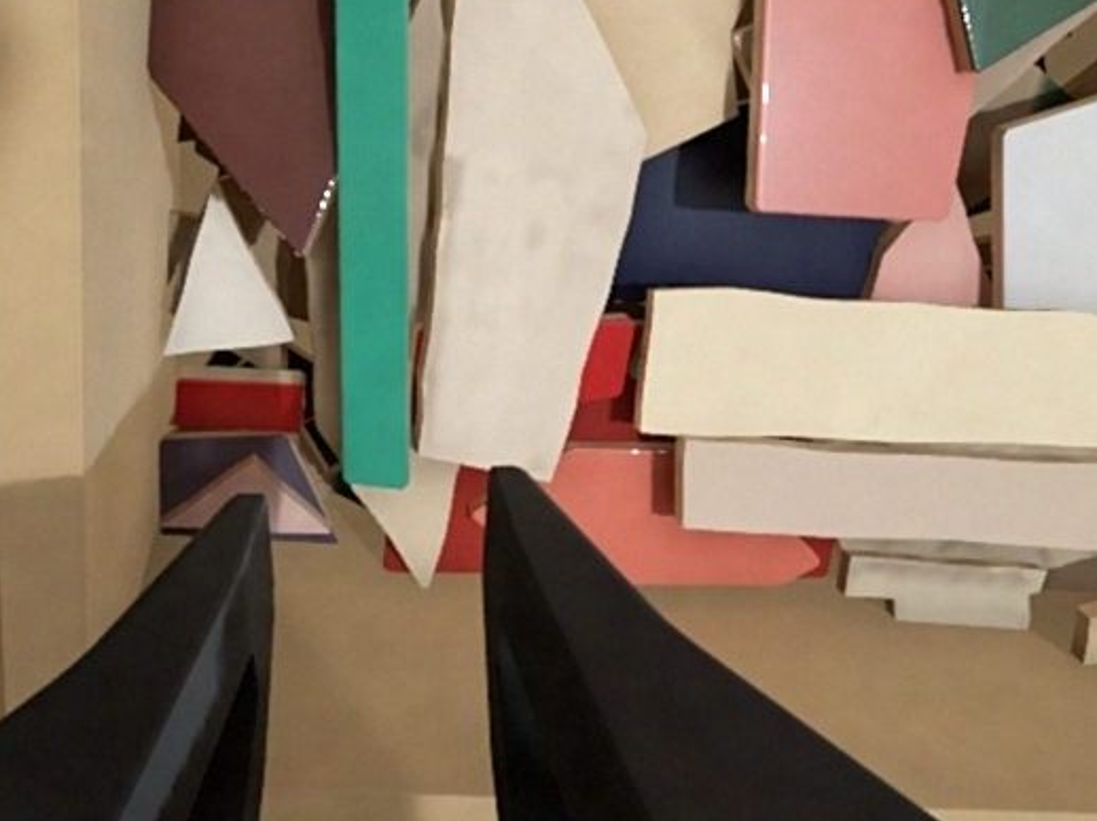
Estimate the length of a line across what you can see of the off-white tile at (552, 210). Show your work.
Real size: about 2.7 cm
Edge pixels: (436, 201), (628, 217)
Apparent size = sqrt((628 - 436)^2 + (217 - 201)^2) = 193 px
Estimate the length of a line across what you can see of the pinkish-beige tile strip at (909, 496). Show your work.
Real size: about 1.5 cm
Edge pixels: (907, 539), (912, 446)
Apparent size = sqrt((912 - 907)^2 + (539 - 446)^2) = 93 px
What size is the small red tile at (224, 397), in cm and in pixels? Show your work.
Real size: about 2.0 cm
Edge pixels: (175, 395), (304, 402)
Apparent size = sqrt((304 - 175)^2 + (402 - 395)^2) = 129 px
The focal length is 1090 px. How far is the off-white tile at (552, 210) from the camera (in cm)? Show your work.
Depth = focal length * real size / apparent size = 1090 * 2.7 / 193 = 15.2 cm
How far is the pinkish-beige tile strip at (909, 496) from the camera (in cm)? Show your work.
Depth = focal length * real size / apparent size = 1090 * 1.5 / 93 = 17.6 cm
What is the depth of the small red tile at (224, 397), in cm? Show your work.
Depth = focal length * real size / apparent size = 1090 * 2.0 / 129 = 16.9 cm
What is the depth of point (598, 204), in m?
0.149
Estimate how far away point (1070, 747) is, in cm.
15.0
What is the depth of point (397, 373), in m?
0.142
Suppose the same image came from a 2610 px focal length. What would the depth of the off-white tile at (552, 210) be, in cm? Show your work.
Depth = focal length * real size / apparent size = 2610 * 2.7 / 193 = 36.5 cm
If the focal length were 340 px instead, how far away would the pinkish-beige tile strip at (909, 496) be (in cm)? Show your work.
Depth = focal length * real size / apparent size = 340 * 1.5 / 93 = 5.5 cm
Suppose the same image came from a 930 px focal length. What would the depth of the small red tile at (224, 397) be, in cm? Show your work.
Depth = focal length * real size / apparent size = 930 * 2.0 / 129 = 14.4 cm
